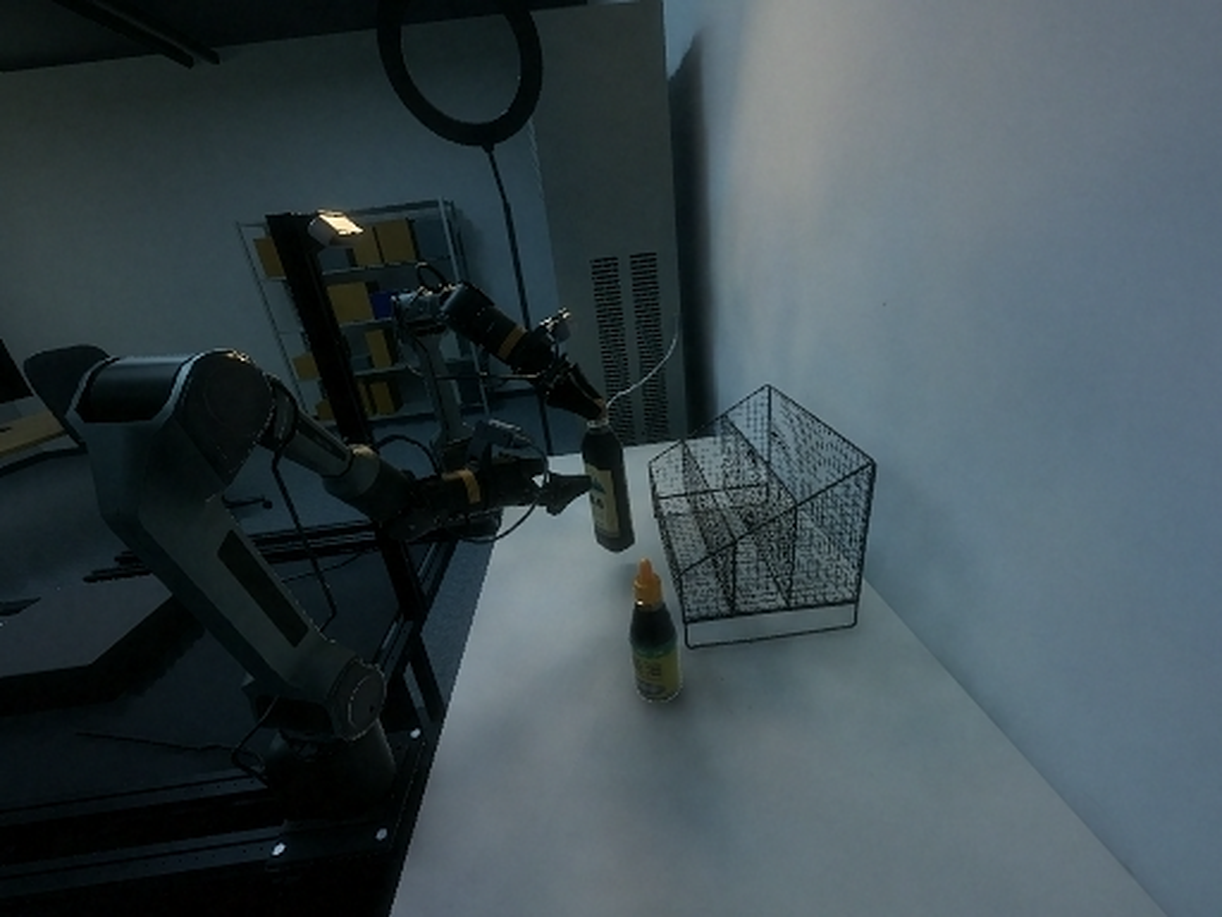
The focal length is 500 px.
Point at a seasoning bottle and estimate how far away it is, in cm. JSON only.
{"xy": [655, 622], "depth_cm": 53.8}
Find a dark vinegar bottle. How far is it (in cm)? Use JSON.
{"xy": [612, 500], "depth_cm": 75.2}
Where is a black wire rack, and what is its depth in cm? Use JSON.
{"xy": [753, 454], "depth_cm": 74.0}
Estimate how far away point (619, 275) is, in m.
1.331
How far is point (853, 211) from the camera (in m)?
0.638
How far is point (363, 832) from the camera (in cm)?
46.1
